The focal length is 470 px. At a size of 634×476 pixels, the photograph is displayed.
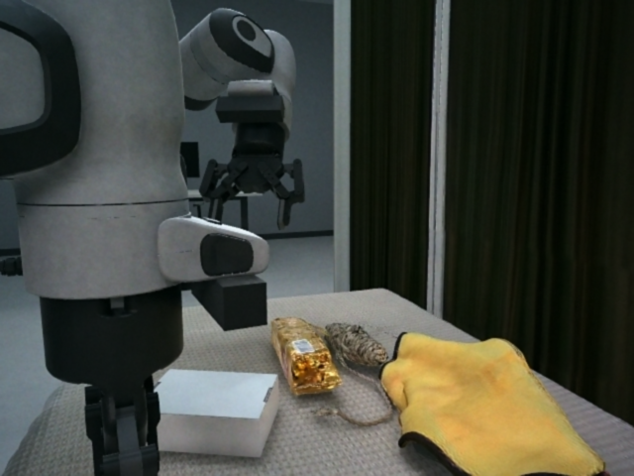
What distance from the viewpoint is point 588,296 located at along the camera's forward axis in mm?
763

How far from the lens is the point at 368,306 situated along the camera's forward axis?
0.908 m

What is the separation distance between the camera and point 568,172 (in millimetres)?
766

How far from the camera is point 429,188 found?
1032 millimetres

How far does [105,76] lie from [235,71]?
49.0cm

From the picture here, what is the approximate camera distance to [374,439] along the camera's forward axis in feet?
1.551

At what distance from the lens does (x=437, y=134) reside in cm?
97.9

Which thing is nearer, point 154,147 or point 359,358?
point 154,147

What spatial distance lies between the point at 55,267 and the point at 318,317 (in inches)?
25.35

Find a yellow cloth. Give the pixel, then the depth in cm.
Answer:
(451, 401), 48.9 cm

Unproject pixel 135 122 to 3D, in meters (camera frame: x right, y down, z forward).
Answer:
(-0.089, -0.056, 0.230)

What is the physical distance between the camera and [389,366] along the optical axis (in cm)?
58.7

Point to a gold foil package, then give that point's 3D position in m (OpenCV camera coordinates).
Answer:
(296,350), at (-0.025, 0.137, 0.575)

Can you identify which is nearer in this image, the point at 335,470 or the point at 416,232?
the point at 335,470

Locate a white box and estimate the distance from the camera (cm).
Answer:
[226,421], 44.4 cm

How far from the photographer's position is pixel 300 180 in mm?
657

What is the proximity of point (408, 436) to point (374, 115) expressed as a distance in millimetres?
984

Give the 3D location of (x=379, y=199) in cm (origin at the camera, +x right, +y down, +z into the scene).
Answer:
(16.9, -10.3, 126.9)

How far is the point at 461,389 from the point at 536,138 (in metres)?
0.499

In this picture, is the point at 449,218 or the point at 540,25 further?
the point at 449,218
